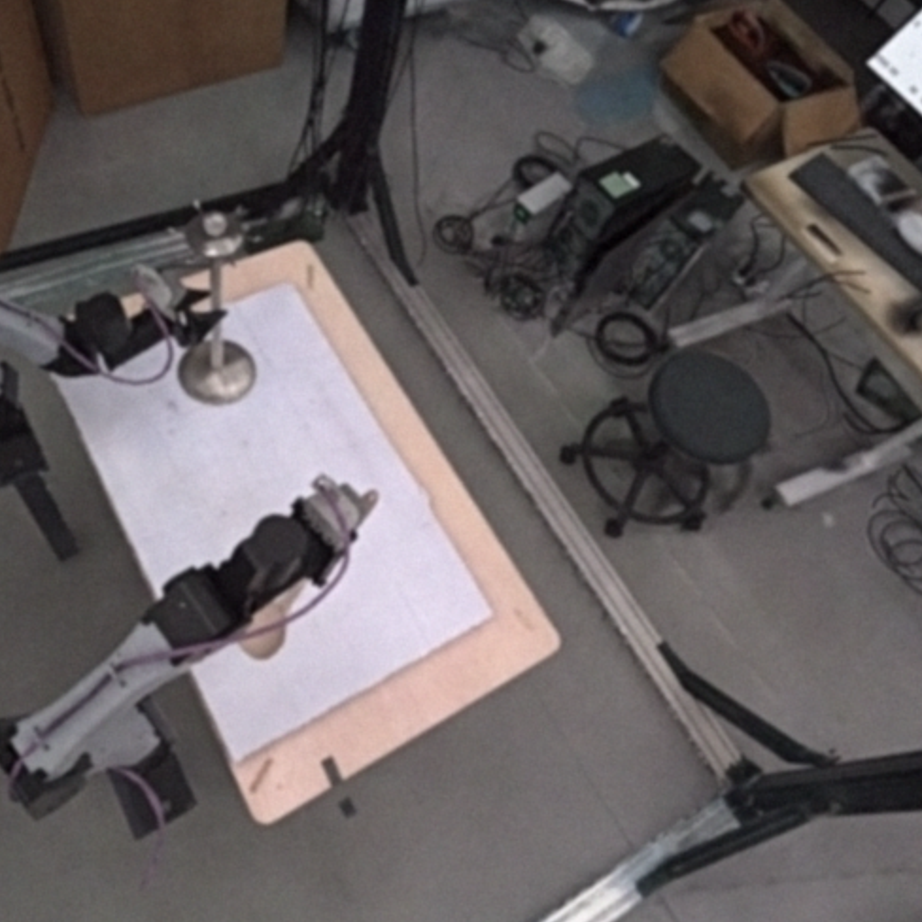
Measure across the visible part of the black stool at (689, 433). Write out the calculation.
Real size ≈ 48.3 cm
Endpoints: (611, 506), (751, 376)
Apparent size = √((751 - 611)² + (506 - 376)²) = 191 px
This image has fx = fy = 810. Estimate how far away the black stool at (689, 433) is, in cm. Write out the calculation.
Depth = focal length × real size / apparent size = 810 × 48.3 / 191 = 204.8 cm
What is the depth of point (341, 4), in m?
2.757
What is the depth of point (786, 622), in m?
2.210
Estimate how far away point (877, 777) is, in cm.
154.6
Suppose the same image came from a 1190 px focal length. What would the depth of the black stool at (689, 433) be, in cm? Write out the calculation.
Depth = focal length × real size / apparent size = 1190 × 48.3 / 191 = 300.9 cm
